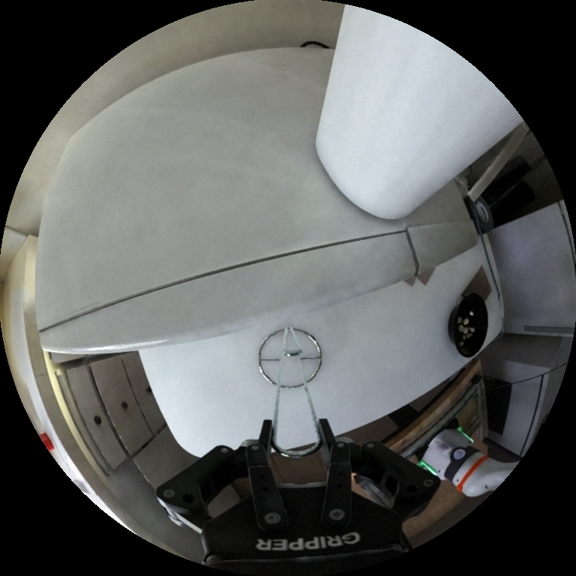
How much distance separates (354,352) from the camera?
16.52 inches

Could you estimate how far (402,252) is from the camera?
4.81 inches

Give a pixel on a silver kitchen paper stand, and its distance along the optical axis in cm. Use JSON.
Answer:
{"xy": [319, 445], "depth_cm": 11.0}

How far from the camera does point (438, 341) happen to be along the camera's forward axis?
1.398 ft

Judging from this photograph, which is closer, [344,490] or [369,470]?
[344,490]

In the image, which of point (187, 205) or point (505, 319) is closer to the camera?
point (187, 205)

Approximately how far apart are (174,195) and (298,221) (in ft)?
0.311

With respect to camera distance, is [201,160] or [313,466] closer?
[201,160]

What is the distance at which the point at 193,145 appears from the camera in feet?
0.407

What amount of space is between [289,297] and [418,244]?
0.101 meters

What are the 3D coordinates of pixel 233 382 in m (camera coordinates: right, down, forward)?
(-0.123, 0.215, 0.407)

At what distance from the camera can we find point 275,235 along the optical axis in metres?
0.121

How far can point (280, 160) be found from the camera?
125 millimetres

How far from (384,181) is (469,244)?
0.121 metres

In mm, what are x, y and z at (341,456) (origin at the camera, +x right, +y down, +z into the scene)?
(31, 97, 84)

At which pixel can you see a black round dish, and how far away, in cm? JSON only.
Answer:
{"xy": [482, 315], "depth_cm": 39.5}

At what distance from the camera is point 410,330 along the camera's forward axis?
1.402 ft

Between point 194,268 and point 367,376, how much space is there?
446mm

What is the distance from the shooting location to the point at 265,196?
0.123 metres
